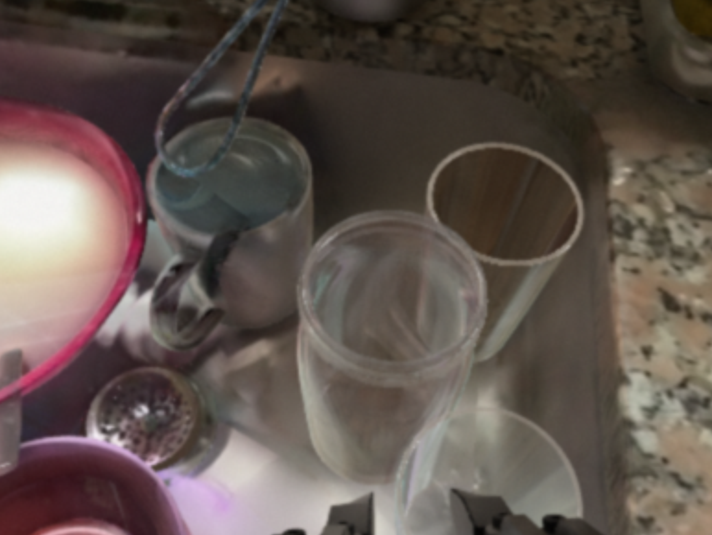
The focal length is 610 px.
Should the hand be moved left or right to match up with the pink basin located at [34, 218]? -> left
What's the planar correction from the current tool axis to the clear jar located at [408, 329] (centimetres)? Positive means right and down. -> [0.2, -6.1]
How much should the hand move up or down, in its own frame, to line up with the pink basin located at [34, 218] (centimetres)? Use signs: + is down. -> -11.7
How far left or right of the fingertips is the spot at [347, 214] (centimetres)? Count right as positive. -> -3.1
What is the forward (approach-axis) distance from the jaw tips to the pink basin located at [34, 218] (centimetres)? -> 8.8
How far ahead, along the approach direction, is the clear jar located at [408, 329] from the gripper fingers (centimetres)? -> 6.9
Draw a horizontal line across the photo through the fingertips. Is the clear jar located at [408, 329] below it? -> no
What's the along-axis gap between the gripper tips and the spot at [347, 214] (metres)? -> 0.160
